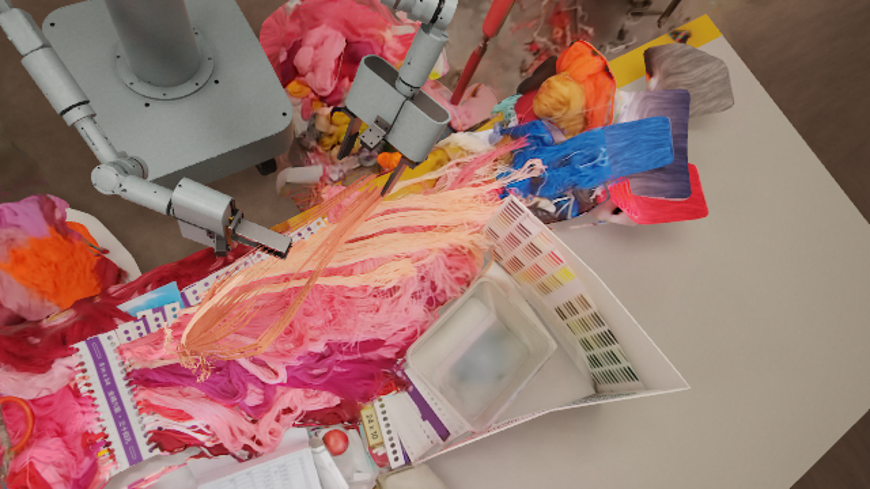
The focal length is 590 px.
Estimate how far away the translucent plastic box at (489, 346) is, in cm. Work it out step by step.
Physical size ≈ 25.5 cm
Edge pixels: (437, 399), (524, 312)
Size in the image = √((524 - 437)² + (399 - 312)²) = 123 px
Depth = focal length · physical size / size in the image = 590 · 25.5 / 123 = 122.3 cm
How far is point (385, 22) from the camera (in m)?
2.055
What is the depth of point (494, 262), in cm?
134.5
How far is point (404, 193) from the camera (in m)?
1.377
